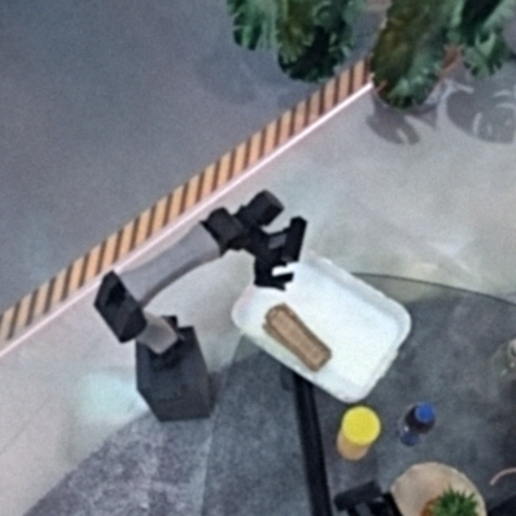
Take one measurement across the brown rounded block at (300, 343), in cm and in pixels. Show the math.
Actual span ~ 17.8 cm
Edges: (268, 310), (323, 366)
Span in the image = sqrt((323 - 268)**2 + (366 - 310)**2) = 78 px
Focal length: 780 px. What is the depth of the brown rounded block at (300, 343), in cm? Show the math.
Distance from the camera = focal length * actual span / span in the image = 780 * 17.8 / 78 = 178.0 cm
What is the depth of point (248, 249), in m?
1.522
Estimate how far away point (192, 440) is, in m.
2.088
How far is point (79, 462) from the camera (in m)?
2.073
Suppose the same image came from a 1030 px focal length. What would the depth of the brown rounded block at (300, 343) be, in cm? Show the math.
Distance from the camera = focal length * actual span / span in the image = 1030 * 17.8 / 78 = 235.1 cm
